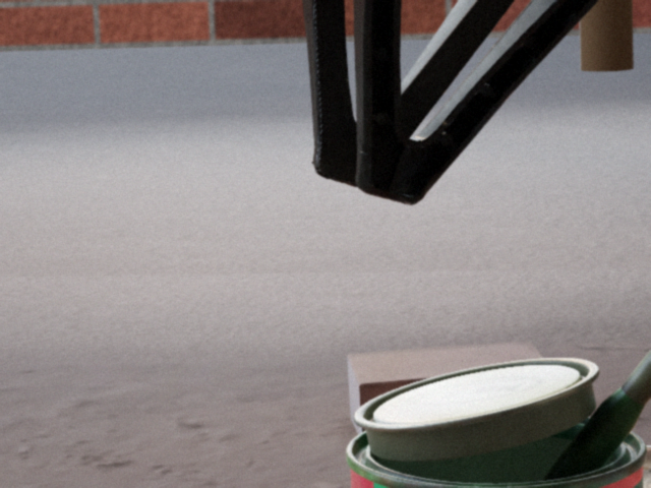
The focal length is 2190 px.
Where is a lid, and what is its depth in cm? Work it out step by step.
Position in the image: (493, 390)
Opposite edges: (366, 433), (592, 388)
Span in pixels = √((592 − 366)² + (433 − 388)²) = 230 px
Physical span ≈ 6.9 cm
Distance from the camera = focal length × physical span ÷ span in pixels = 2190 × 6.9 ÷ 230 = 65.7 cm
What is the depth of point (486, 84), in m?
0.476
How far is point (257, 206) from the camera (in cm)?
202.5
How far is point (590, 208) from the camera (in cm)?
193.3
